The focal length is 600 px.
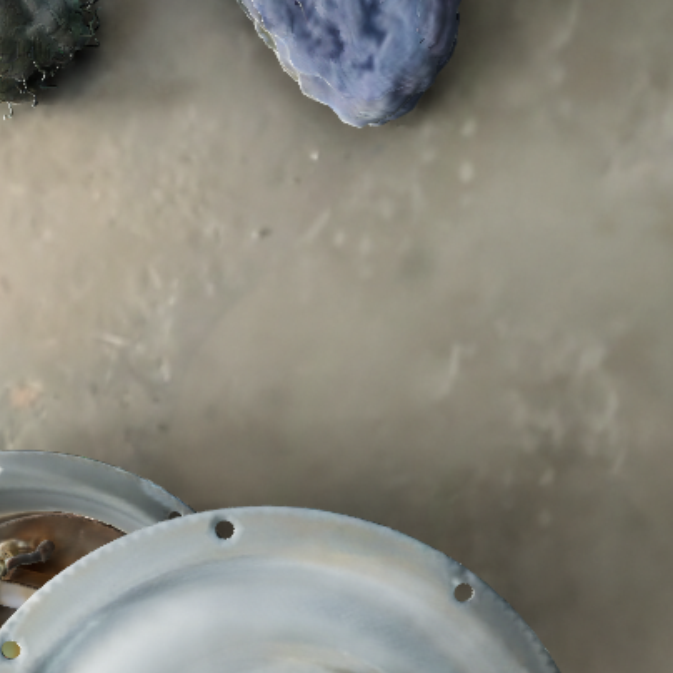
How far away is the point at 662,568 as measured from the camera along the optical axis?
21.3cm

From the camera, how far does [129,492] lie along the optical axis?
0.147 meters

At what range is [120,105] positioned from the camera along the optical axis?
0.179 meters

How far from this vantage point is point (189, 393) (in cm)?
18.3

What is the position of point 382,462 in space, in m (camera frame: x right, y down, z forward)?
(0.013, 0.041, 0.195)

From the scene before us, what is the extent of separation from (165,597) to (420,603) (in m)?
0.052

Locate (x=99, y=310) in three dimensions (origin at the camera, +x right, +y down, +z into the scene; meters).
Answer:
(-0.075, -0.008, 0.178)

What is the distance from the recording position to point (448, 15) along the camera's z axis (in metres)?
0.173

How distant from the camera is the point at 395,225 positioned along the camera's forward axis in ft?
0.642

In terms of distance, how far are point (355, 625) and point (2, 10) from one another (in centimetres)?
17.7

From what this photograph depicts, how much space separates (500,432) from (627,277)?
62mm

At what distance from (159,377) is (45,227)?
5.8 cm

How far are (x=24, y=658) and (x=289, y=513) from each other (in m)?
0.062

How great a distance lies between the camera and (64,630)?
0.109 m

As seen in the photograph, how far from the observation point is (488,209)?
0.201 meters

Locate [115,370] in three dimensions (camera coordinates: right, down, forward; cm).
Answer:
(-7.0, 1.1, 17.9)

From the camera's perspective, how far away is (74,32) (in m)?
0.163

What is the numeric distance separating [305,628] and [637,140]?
0.178 m
